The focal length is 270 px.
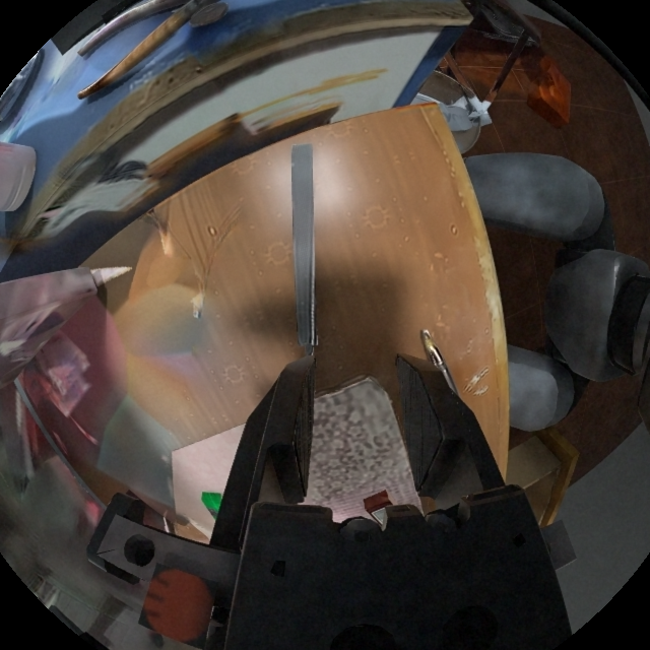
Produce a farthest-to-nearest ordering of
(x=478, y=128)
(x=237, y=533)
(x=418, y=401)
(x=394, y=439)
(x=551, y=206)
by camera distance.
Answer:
(x=478, y=128) > (x=551, y=206) > (x=394, y=439) > (x=418, y=401) > (x=237, y=533)

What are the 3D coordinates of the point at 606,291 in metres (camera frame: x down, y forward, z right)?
(-0.030, 0.150, 0.253)

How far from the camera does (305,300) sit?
0.13 m

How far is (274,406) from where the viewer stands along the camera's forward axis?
0.209 ft

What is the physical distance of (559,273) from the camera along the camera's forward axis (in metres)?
0.22

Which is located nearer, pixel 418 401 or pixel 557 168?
pixel 418 401

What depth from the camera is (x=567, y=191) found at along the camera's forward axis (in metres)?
0.17

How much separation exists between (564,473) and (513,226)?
314mm

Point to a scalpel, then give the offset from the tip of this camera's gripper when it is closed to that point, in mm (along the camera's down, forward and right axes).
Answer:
(307, 311), offset (-16, 23, -22)

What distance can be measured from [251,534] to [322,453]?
0.14 meters

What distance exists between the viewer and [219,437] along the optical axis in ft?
0.49

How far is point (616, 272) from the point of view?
0.458 feet

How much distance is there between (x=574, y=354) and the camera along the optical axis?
0.19 metres

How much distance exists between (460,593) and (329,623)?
0.01m

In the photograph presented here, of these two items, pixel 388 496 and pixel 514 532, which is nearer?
pixel 514 532

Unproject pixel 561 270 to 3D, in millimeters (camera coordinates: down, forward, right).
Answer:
(-59, 213, 255)

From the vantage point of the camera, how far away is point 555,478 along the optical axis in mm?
230

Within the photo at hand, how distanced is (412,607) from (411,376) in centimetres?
7.0
